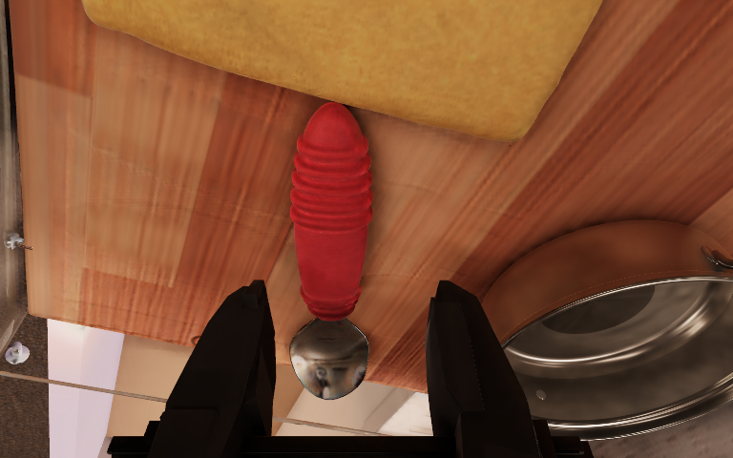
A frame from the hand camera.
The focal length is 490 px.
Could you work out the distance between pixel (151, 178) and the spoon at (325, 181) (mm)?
53 mm.
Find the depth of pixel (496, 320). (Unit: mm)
159 mm.
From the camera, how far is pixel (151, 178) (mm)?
139 mm.
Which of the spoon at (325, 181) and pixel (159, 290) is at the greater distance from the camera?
Pixel (159, 290).
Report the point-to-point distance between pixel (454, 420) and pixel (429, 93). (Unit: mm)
72 mm.
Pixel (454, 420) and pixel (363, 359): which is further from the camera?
Pixel (363, 359).
